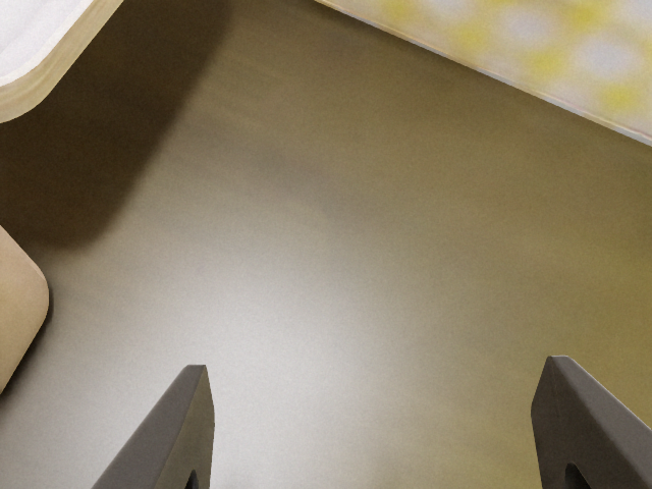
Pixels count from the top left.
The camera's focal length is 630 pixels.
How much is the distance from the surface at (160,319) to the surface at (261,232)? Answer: ~6 centimeters
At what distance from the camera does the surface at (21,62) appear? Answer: ~20 centimeters
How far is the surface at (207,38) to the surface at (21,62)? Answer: ~15 centimeters
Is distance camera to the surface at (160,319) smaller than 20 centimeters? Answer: no
